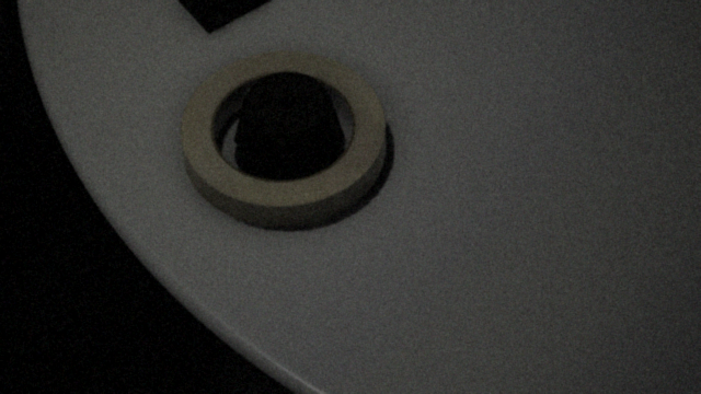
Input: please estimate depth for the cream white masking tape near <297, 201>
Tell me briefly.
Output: That's 143 cm.
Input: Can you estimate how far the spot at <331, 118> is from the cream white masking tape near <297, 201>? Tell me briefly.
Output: Looks like 5 cm.
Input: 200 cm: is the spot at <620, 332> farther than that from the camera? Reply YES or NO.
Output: NO
